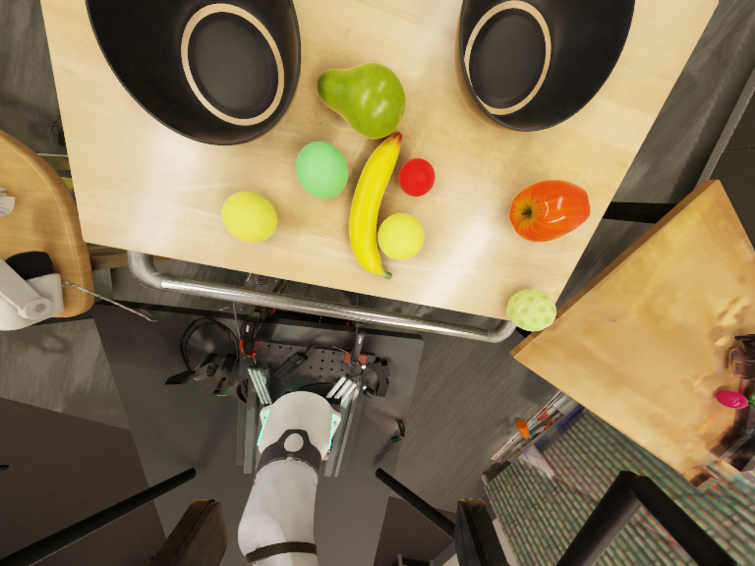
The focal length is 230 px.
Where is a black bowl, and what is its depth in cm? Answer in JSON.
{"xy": [515, 71], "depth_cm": 27.9}
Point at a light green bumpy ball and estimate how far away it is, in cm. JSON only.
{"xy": [531, 309], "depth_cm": 34.0}
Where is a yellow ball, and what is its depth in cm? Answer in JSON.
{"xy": [261, 216], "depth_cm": 26.8}
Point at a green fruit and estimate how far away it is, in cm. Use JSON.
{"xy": [378, 111], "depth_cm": 23.2}
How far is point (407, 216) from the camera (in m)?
0.290
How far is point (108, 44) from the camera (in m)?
0.203
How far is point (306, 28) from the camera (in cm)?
25.3
